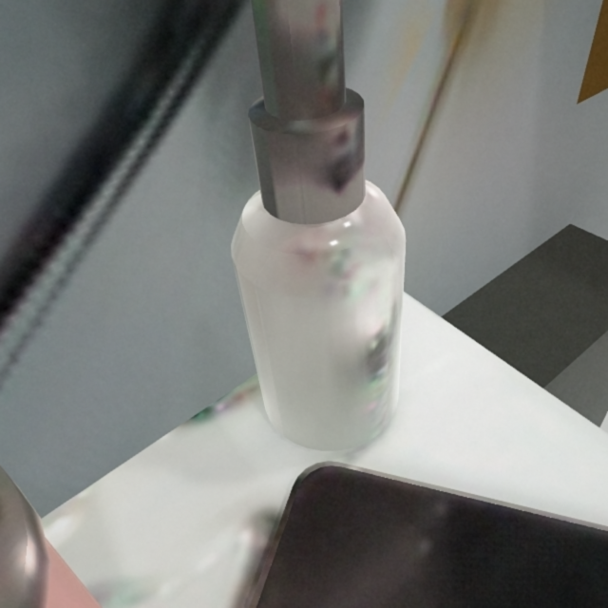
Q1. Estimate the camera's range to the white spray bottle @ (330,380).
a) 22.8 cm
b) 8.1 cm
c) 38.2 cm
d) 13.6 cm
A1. d

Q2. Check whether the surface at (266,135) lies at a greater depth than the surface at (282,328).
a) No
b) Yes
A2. a

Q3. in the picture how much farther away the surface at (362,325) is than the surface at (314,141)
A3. 2.3 cm

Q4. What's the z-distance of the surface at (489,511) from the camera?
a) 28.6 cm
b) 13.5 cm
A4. b

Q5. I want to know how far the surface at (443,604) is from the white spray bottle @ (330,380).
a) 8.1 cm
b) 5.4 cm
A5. b

